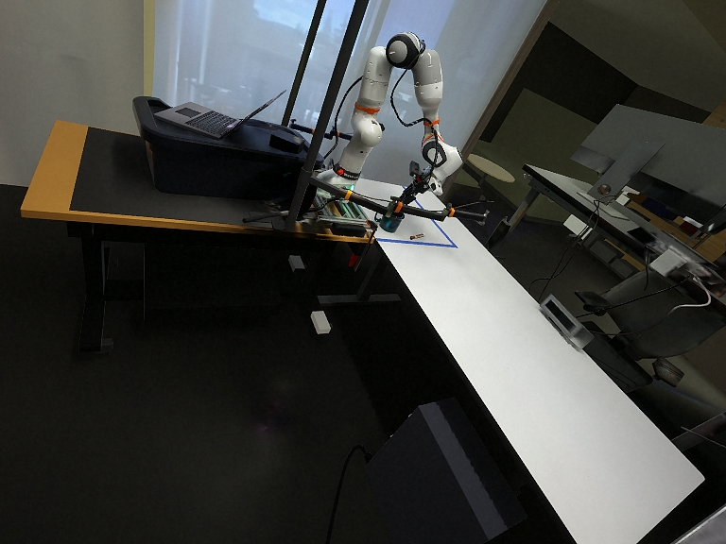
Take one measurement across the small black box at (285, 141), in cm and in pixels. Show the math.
Real size ≈ 13.1 cm
Edges: (270, 136), (302, 148)
Apparent size = sqrt((302 - 270)^2 + (148 - 136)^2) = 34 px
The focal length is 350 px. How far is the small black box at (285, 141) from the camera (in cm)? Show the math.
Depth = focal length * real size / apparent size = 350 * 13.1 / 34 = 134.9 cm
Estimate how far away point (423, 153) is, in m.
1.48
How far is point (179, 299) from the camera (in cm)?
155.6
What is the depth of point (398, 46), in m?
1.23
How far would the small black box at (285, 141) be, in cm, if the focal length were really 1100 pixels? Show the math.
Depth = focal length * real size / apparent size = 1100 * 13.1 / 34 = 423.8 cm
